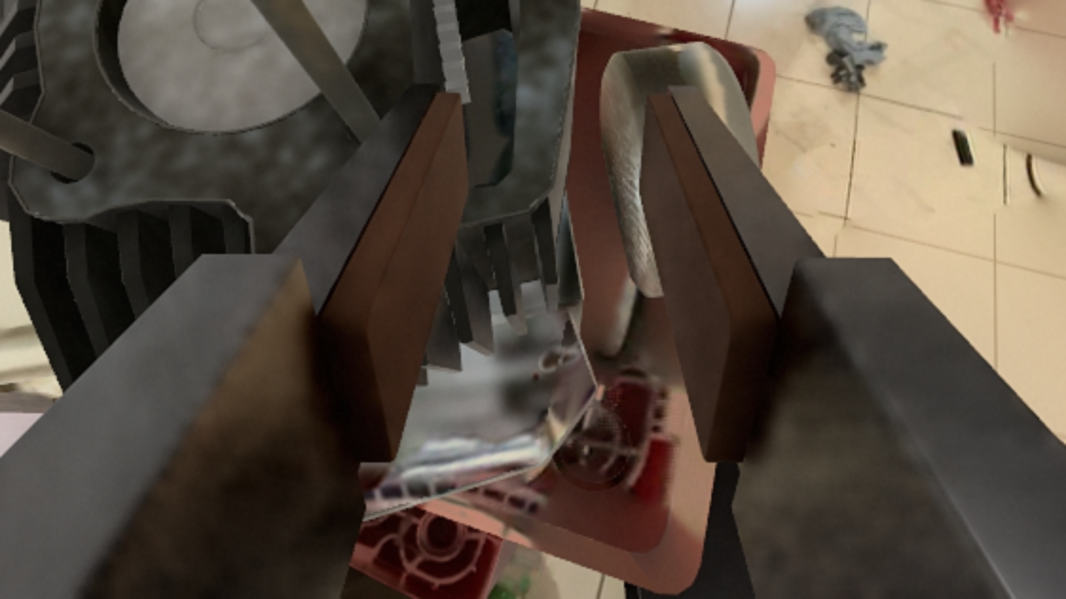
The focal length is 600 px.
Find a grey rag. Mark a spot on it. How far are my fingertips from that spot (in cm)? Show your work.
Where the fingertips would meet: pixel (553, 143), depth ~ 8.3 cm
Grey rag: pixel (833, 38), depth ~ 127.6 cm
Forward = object depth - fingertip depth = 127.6 - 8.3 = 119.3 cm
Right of the fingertips ~ 57.7 cm
Down from the fingertips ~ -37.8 cm
Distance = sqrt(forward**2 + right**2 + down**2) = sqrt(119.3**2 + 57.7**2 + (-37.8)**2) = 137.8 cm
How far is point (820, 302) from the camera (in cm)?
3.4
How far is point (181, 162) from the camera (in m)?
0.11
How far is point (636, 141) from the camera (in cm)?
22.5
